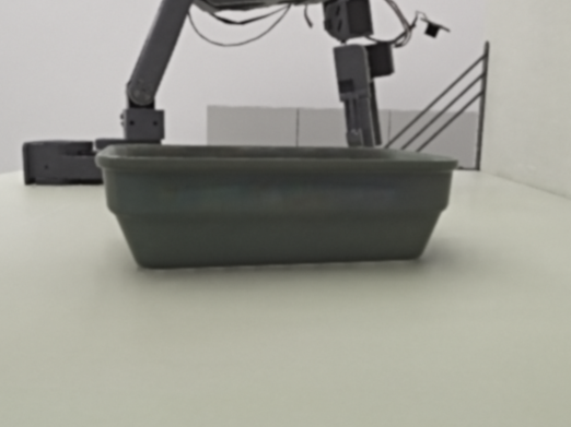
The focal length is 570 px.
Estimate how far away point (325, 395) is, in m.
0.14
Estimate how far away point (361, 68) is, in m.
0.57
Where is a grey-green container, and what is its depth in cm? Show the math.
Location: (209, 212)
Edge pixels: (107, 207), (447, 207)
Span in the image = 447 − 107 = 340 px
Actual span ≈ 15.3 cm
Distance = focal length × actual span ÷ span in the image = 570 × 15.3 ÷ 340 = 25.6 cm
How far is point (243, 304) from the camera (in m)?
0.21
